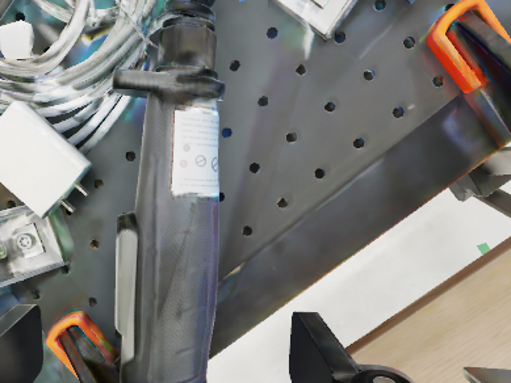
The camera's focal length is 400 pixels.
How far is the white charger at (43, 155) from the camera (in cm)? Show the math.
Physical size ≈ 3.9 cm
Endpoints: (11, 192), (62, 135)
Apparent size = √((62 − 11)² + (192 − 135)²) = 76 px
Depth = focal length × physical size ÷ apparent size = 400 × 3.9 ÷ 76 = 20.5 cm
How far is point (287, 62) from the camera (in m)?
0.217
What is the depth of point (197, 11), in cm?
16.8
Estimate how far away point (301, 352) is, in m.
0.109
